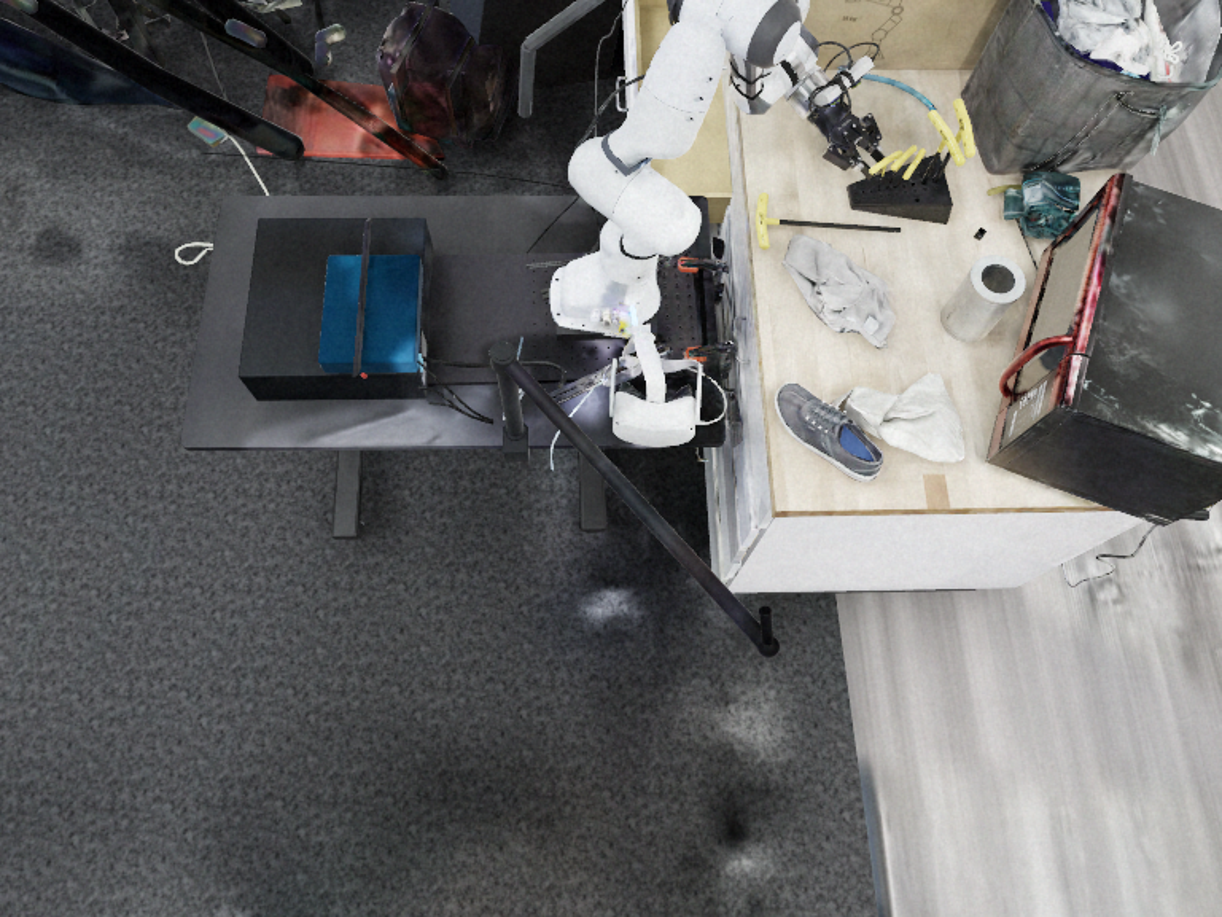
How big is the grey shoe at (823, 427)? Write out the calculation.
True size ≈ 23.3 cm
Edges: (774, 394), (881, 467)
Apparent size = √((881 − 774)² + (467 − 394)²) = 130 px
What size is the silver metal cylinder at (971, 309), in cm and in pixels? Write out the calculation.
True size ≈ 17.8 cm
Edges: (950, 335), (1012, 261)
Apparent size = √((1012 − 950)² + (335 − 261)²) = 97 px
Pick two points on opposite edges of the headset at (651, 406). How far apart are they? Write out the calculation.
True size ≈ 22.1 cm
Edges: (651, 333), (651, 447)
Apparent size = 447 − 333 = 114 px
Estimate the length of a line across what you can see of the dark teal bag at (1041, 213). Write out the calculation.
True size ≈ 14.8 cm
Edges: (1041, 171), (1041, 240)
Apparent size = 240 − 171 = 69 px
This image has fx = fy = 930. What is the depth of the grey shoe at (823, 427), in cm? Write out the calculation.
Distance = focal length × true size / apparent size = 930 × 23.3 / 130 = 166.7 cm
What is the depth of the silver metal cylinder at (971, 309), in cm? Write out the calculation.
Distance = focal length × true size / apparent size = 930 × 17.8 / 97 = 170.7 cm
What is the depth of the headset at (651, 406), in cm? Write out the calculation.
Distance = focal length × true size / apparent size = 930 × 22.1 / 114 = 180.3 cm
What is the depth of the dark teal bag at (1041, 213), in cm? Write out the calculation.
Distance = focal length × true size / apparent size = 930 × 14.8 / 69 = 199.5 cm
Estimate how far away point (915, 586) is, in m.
2.40
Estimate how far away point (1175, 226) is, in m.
1.58
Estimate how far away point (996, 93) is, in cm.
188.0
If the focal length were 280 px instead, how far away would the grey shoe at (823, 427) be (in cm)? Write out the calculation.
Distance = focal length × true size / apparent size = 280 × 23.3 / 130 = 50.2 cm
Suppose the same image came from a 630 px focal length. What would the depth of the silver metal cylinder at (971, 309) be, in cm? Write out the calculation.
Distance = focal length × true size / apparent size = 630 × 17.8 / 97 = 115.6 cm
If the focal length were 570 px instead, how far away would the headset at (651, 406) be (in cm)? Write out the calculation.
Distance = focal length × true size / apparent size = 570 × 22.1 / 114 = 110.5 cm
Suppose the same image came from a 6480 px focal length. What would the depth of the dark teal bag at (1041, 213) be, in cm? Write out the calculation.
Distance = focal length × true size / apparent size = 6480 × 14.8 / 69 = 1389.9 cm
